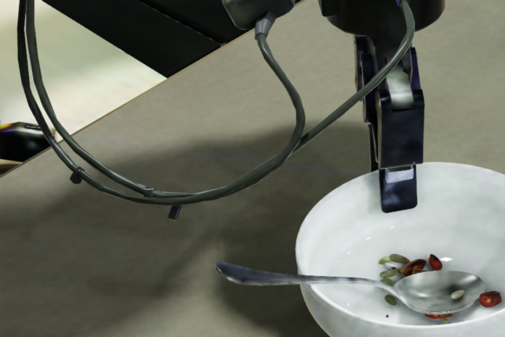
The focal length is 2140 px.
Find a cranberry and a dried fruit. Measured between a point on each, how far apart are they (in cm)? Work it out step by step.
Cranberry: at (491, 297), depth: about 133.4 cm
Dried fruit: at (412, 270), depth: about 136.1 cm
Gap in the image plane: about 5.1 cm
Depth gap = 136.1 - 133.4 = 2.7 cm
Distance = sqrt(gap in the image plane^2 + depth gap^2) = sqrt(5.1^2 + 2.7^2) = 5.8 cm
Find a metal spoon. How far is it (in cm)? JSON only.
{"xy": [436, 286], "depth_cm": 135.3}
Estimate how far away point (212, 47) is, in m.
3.277
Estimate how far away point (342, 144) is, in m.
1.511
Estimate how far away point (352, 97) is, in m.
1.204
